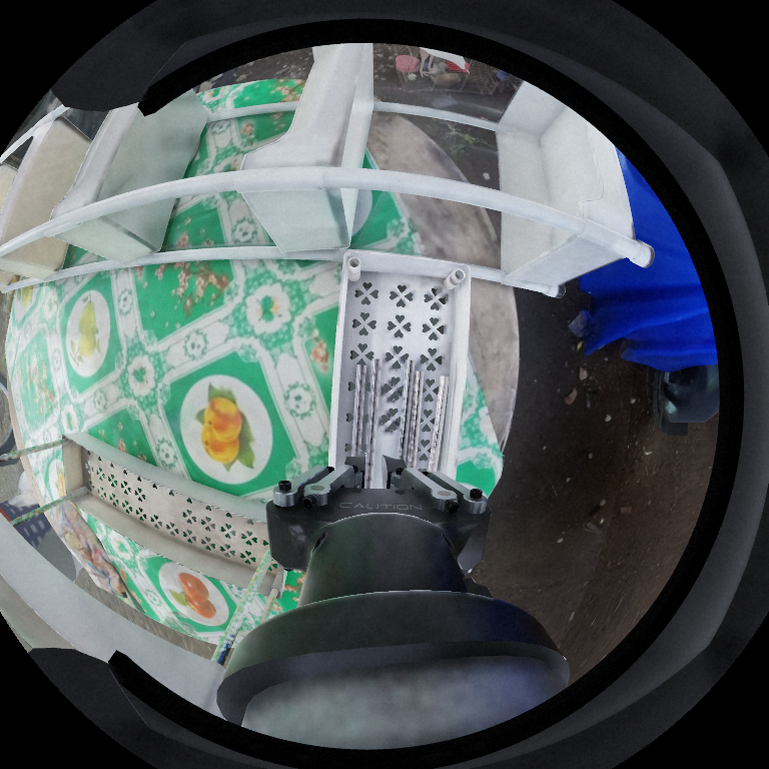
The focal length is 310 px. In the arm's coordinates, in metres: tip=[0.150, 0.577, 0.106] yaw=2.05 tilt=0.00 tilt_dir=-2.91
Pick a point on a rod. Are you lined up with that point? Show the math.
Rod: at (369, 455)
Going straight down, the gripper lands at: (372, 450)
Gap right in the image ≈ -0.002 m
Gap up in the image ≈ -0.004 m
Image right, in the arm's axes = (cos(yaw), sin(yaw)) = (cos(2.05), sin(2.05)) = (-0.461, 0.887)
Image up, in the arm's axes = (-sin(yaw), cos(yaw)) = (-0.887, -0.461)
Move = gap right * image right + gap up * image up = -0.002 * (-0.461, 0.887) + (-0.004) * (-0.887, -0.461) = (0.004, 0.000) m
New position = tip + move = (0.150, 0.577) + (0.004, 0.000) = (0.154, 0.577) m
Distance to move = sqrt(0.004^2 + 0.000^2) = 0.004 m
Lined up (within 0.02 m)? 0.004 < 0.02, so yes
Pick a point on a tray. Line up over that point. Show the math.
Tray: at (417, 270)
Going straight down, the gripper lands at: (372, 450)
Gap right in the image ≈ 0.027 m
Gap up in the image ≈ 0.152 m
Image right, in the arm's axes = (cos(yaw), sin(yaw)) = (cos(2.05), sin(2.05)) = (-0.461, 0.887)
Image up, in the arm's axes = (-sin(yaw), cos(yaw)) = (-0.887, -0.461)
Move = gap right * image right + gap up * image up = 0.027 * (-0.461, 0.887) + 0.152 * (-0.887, -0.461) = (-0.147, -0.046) m
New position = tip + move = (0.150, 0.577) + (-0.147, -0.046) = (0.003, 0.531) m
Distance to move = sqrt((-0.147)^2 + (-0.046)^2) = 0.154 m
Lined up already (within 0.02 m)? 0.154 >= 0.02, so no
